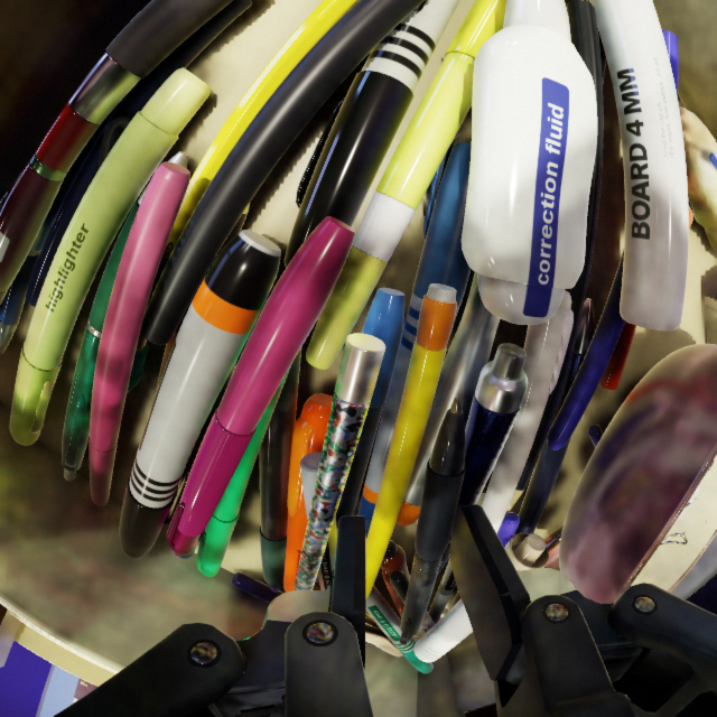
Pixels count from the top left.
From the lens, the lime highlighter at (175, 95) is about 5 centimeters away.
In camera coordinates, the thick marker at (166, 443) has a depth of 8 centimeters.
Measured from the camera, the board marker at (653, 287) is 6 centimeters away.
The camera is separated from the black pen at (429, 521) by 10 centimeters.
